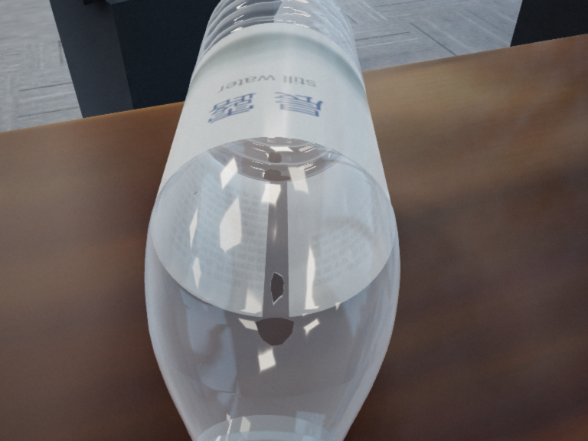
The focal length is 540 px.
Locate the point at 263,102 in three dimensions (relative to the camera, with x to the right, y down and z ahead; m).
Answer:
(-0.007, -0.029, 0.133)

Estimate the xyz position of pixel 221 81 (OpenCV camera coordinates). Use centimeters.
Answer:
(-2.0, -3.8, 14.9)

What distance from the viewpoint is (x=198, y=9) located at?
16.35 inches

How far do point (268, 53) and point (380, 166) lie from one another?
47mm

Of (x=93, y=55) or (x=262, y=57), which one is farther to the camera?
(x=93, y=55)

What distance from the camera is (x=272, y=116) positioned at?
12.8cm

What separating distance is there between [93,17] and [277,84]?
12.88 inches

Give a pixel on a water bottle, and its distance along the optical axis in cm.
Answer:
[262, 233], 10.4 cm

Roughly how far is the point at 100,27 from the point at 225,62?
0.961 feet

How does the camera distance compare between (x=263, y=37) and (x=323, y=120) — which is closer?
(x=323, y=120)

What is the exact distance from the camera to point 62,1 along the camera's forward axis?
0.448 meters

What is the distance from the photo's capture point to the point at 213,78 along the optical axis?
6.07 inches

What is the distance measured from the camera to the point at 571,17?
0.932 metres

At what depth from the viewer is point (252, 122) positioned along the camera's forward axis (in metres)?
0.127

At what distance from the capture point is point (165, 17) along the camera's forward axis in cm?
40.1

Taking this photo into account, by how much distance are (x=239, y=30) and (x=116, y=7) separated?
0.242 metres

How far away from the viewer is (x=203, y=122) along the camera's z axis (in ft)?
0.446

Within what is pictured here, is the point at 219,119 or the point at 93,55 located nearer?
the point at 219,119
